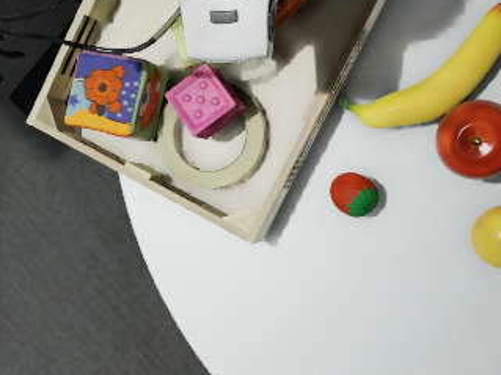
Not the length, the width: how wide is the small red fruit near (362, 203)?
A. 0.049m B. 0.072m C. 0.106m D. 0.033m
A. 0.049m
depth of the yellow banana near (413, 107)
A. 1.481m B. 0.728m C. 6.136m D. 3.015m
B. 0.728m
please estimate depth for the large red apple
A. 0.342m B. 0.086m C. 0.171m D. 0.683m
D. 0.683m
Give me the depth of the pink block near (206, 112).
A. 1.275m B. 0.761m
B. 0.761m
